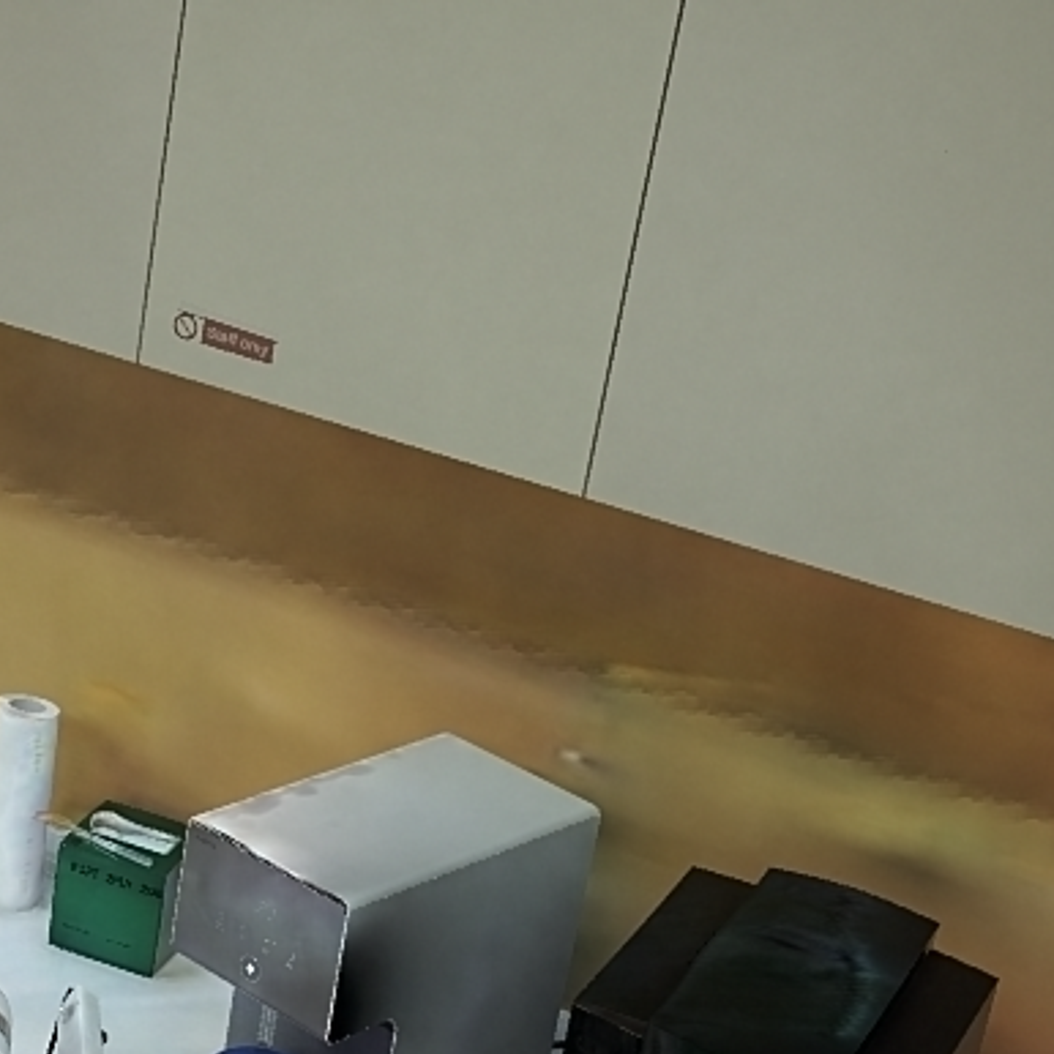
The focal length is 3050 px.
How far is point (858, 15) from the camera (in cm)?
219.9
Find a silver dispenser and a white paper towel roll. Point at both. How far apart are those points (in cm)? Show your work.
Silver dispenser: at (331, 896), depth ≈ 238.2 cm
White paper towel roll: at (20, 793), depth ≈ 301.7 cm
Difference in the image plane ≈ 30.4 cm
Depth difference = 301.7 - 238.2 = 63.5 cm
Straight-line distance = √(difference in the image plane² + depth difference²) = √(30.4² + 63.5²) = 70.4 cm
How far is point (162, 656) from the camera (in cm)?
303.7
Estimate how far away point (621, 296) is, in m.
2.353
